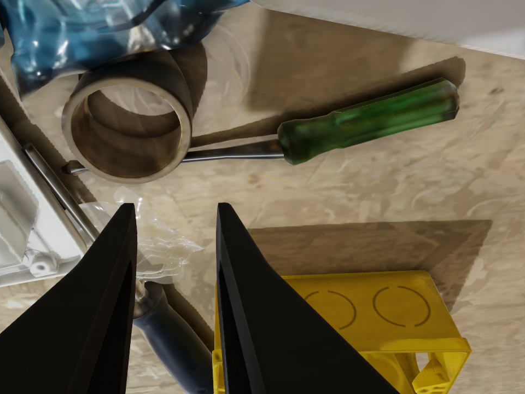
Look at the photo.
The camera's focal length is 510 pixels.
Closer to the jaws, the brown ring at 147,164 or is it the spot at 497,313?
brown ring

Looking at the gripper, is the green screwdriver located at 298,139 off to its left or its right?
right

